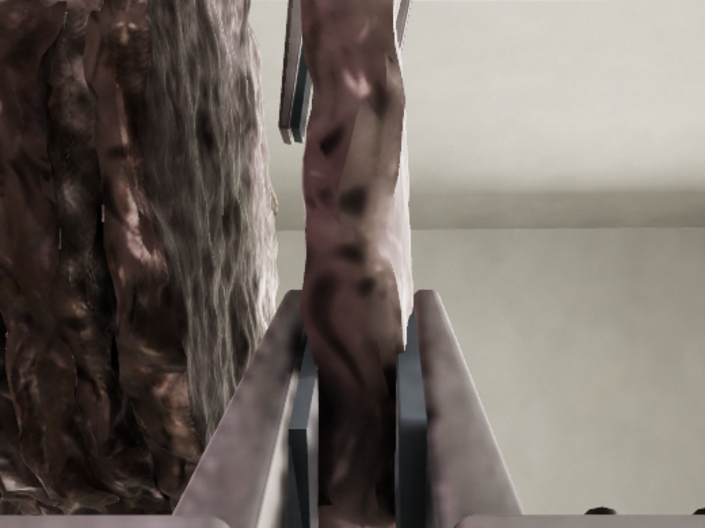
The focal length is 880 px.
Tell me how far into the scene the surface at x=16, y=501 sits, measured from the camera. (in mm) Answer: 227
how far is it the dark seaweed disc at pixel x=48, y=447 to the surface at x=397, y=144
(in mm) Answer: 105
Looking at this photo, would you say the surface at x=345, y=6 is nearer to the camera than the dark seaweed disc at pixel x=48, y=447? Reply YES or NO. Answer: YES
Looking at this photo, what's the depth of the surface at x=397, y=144 in mm? Answer: 115
